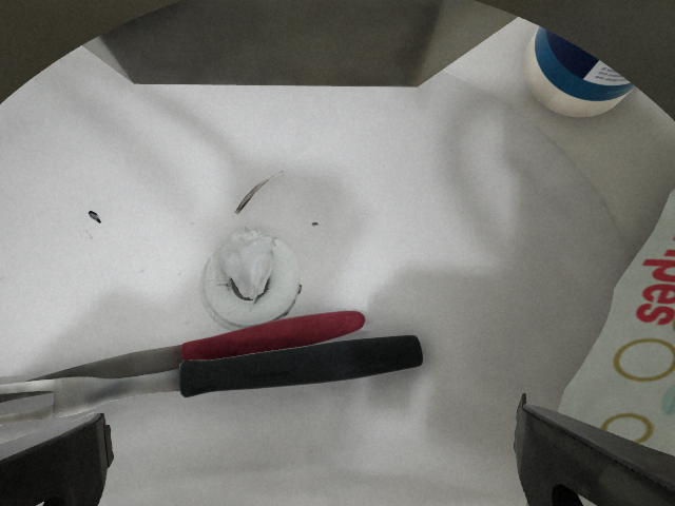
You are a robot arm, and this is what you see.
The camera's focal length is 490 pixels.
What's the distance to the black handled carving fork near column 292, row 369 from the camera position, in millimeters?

around 240mm

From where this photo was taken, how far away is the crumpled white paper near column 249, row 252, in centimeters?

around 29.2cm

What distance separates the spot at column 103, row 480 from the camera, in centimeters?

around 10.6cm

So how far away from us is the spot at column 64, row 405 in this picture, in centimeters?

around 23.3cm

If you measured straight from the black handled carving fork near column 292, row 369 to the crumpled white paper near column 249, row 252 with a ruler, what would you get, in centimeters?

around 8.3cm

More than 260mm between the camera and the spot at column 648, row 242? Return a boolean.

false

